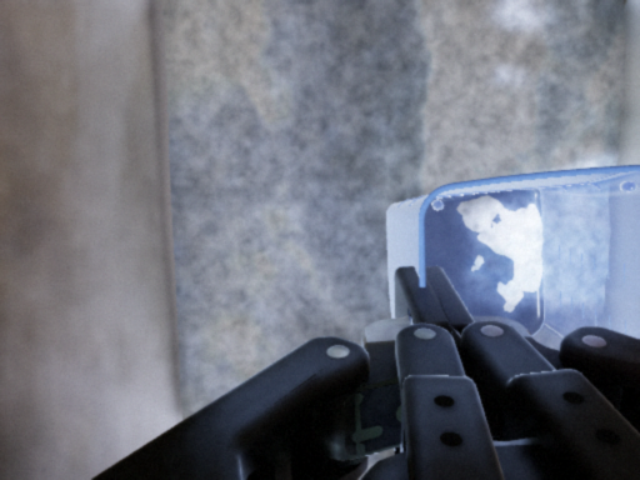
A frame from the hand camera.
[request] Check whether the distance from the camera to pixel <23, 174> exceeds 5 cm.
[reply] Yes
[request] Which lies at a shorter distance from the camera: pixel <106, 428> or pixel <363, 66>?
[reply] Pixel <106, 428>, I think.
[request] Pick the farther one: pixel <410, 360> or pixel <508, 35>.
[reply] Pixel <508, 35> sits farther back.
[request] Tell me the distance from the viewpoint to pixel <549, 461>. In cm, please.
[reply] Around 9.0 cm.
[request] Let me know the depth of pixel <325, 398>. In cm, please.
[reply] Close to 10.9 cm.
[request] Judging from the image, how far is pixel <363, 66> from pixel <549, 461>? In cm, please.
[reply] About 14.7 cm.
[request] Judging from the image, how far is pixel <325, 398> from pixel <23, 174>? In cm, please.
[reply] I get 6.3 cm.
